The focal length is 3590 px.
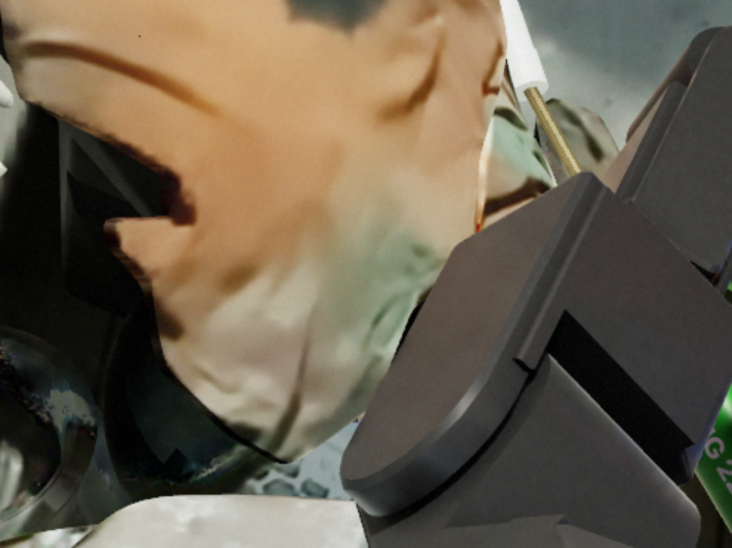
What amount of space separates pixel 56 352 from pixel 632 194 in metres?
0.504

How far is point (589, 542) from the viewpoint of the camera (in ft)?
3.870

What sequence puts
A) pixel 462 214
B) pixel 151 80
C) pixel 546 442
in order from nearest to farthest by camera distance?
pixel 546 442, pixel 151 80, pixel 462 214

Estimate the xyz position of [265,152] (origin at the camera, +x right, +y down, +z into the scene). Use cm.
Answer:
(-4.6, -5.6, 164.7)

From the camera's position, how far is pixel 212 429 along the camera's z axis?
180.0 cm

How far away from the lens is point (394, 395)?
4.436 feet

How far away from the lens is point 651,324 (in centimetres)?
136.9

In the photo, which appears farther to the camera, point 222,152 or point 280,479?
point 280,479

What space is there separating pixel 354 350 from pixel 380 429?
34.1 cm

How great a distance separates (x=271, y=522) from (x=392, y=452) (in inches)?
9.66

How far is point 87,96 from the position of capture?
5.243 ft

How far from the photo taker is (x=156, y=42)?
1.600 meters

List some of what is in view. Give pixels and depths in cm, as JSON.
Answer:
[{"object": "brown cloth", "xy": [277, 21], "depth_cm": 163.7}]

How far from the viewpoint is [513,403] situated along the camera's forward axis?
1.312 metres

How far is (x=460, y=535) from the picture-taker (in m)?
1.252

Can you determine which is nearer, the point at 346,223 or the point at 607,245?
the point at 607,245

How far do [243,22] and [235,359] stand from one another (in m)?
0.158

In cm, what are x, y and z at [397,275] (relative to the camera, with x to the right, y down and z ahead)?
(1.5, 0.1, 169.6)
